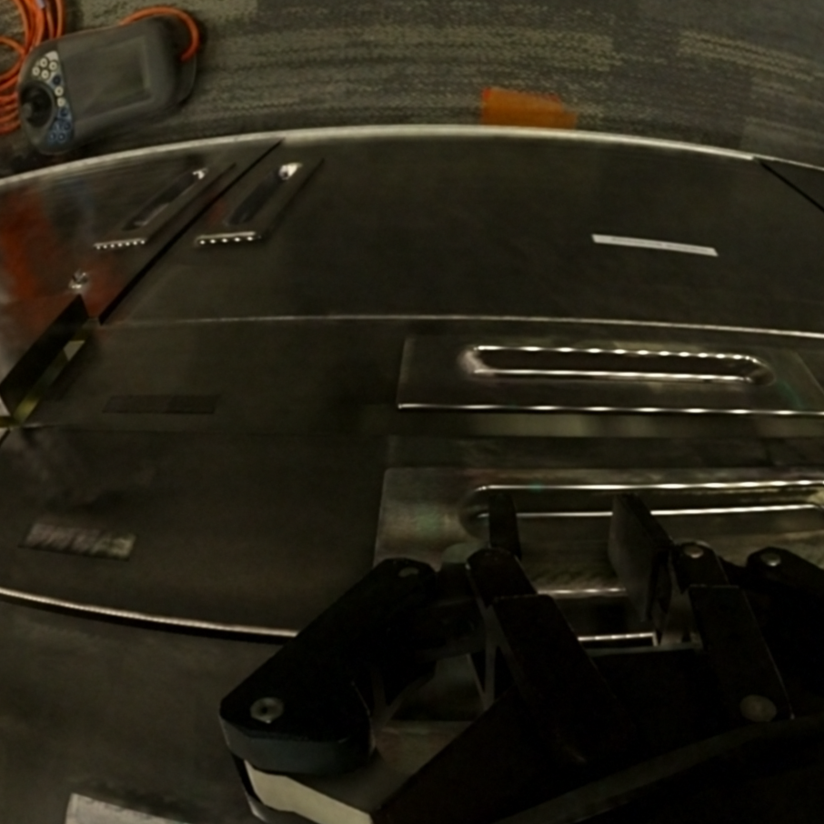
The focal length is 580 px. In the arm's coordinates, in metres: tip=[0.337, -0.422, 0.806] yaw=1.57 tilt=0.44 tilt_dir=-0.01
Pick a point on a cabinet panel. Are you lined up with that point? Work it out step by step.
Cabinet panel: pixel (264, 256)
Where the gripper would land: (486, 94)
Gap right in the image ≈ -0.157 m
Gap up in the image ≈ -0.017 m
Image right, in the arm's axes = (cos(yaw), sin(yaw)) = (cos(1.57), sin(1.57)) = (0.001, 1.000)
Image up, in the arm's axes = (-sin(yaw), cos(yaw)) = (-1.000, 0.001)
Move = gap right × image right + gap up × image up = -0.157 × (0.001, 1.000) + (-0.017) × (-1.000, 0.001) = (0.017, -0.157) m
Goal = tip + move = (0.337, -0.422) + (0.017, -0.157) = (0.354, -0.579) m
Distance to move = √(0.017² + (-0.157)²) = 0.158 m
Lined up (within 0.02 m)? 0.158 ≥ 0.02, so no
